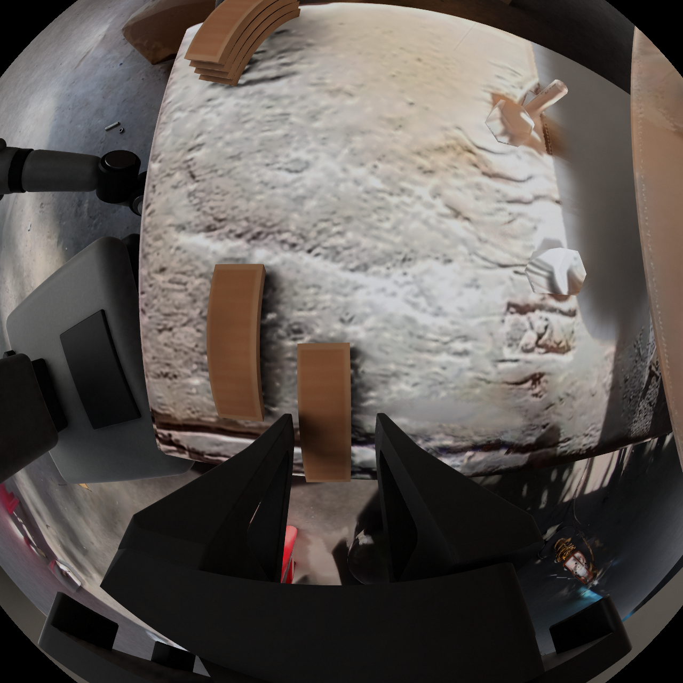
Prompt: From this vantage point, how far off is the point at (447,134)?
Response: ~10.8 cm

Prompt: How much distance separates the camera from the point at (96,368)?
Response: ~40.2 cm

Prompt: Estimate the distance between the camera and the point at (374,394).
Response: ~12.9 cm

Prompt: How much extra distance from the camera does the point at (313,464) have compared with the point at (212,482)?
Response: ~6.5 cm

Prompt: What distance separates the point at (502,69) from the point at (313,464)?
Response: ~23.1 cm

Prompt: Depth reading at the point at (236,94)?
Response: ~10.3 cm

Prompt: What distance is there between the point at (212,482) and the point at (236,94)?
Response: ~15.9 cm

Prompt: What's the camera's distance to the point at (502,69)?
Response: ~9.8 cm

